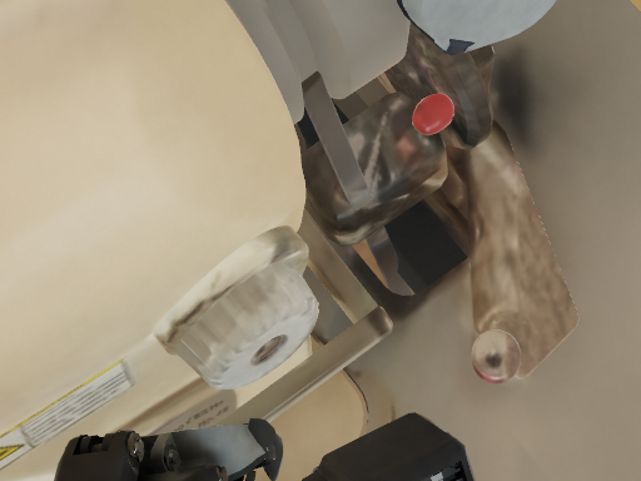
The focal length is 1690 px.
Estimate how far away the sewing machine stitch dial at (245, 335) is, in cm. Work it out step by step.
Real size ≈ 4.2 cm
Endpoints: (197, 374), (307, 286)
Size in the image = √((307 - 197)² + (374 - 286)²) = 141 px
Depth = focal length · real size / size in the image = 1690 · 4.2 / 141 = 50.3 cm
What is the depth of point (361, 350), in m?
0.59
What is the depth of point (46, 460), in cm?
56.6
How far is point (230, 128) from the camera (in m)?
0.46
